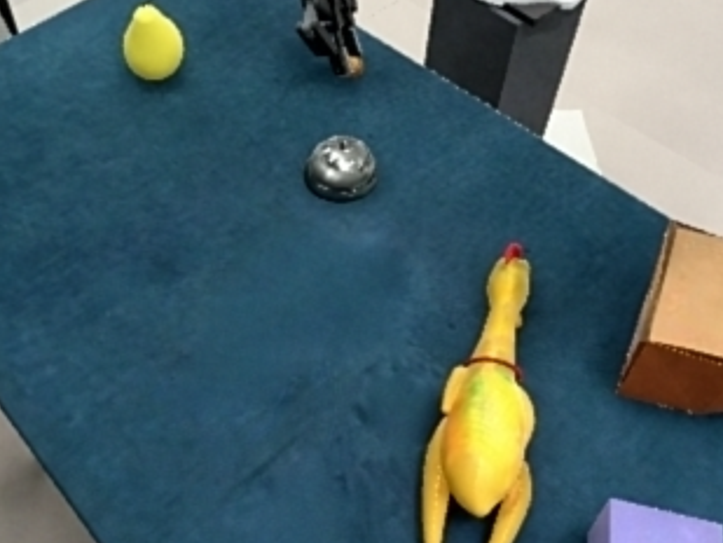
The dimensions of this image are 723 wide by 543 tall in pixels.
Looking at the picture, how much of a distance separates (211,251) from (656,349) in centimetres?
40.7

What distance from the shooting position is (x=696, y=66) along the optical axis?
2164 millimetres

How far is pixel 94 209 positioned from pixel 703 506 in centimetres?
61.9

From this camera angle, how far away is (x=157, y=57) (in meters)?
0.925

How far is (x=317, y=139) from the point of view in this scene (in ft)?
3.000

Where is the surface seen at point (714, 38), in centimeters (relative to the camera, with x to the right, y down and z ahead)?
(87.0, -58.5, 223.5)

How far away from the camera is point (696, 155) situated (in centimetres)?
196.9

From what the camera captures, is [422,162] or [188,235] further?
[422,162]

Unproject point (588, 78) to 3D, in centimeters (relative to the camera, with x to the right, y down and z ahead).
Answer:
(54.2, -47.3, 212.4)

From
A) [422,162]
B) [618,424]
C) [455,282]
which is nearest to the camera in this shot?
[618,424]

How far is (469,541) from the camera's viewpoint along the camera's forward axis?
0.645 m

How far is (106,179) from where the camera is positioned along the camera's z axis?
33.97 inches

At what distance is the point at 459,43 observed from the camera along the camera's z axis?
1.147 metres

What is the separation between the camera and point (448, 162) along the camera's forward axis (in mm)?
900

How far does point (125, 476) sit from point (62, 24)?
65.8 cm

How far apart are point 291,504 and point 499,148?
462 mm
